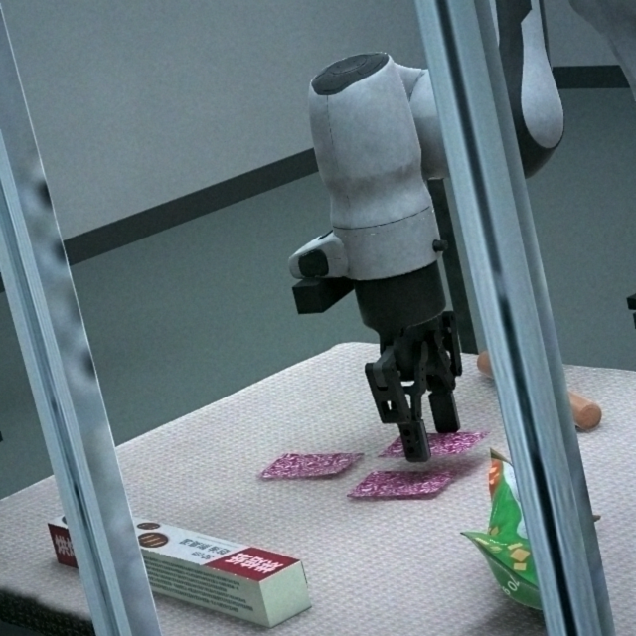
Tell me how far into the scene the playing card at [449, 443] sits, measured from the camera. (in m) Just the number.
Answer: 1.85
What's the distance from my viewpoint to the surface at [358, 112], in m? Just the number.
Answer: 1.73
How far from the camera would you say the surface at [56, 528] is, in m? Just the number.
Answer: 1.82
Which object lies further away from the lens, the surface at [541, 4] or the surface at [511, 534]?
Answer: surface at [541, 4]
How far do you reckon the playing card at [449, 443] is from the surface at [358, 112], in m? Just the number.
Answer: 0.31
What depth does the camera see the surface at [530, 120] at, in m? Just the number.
Answer: 1.75
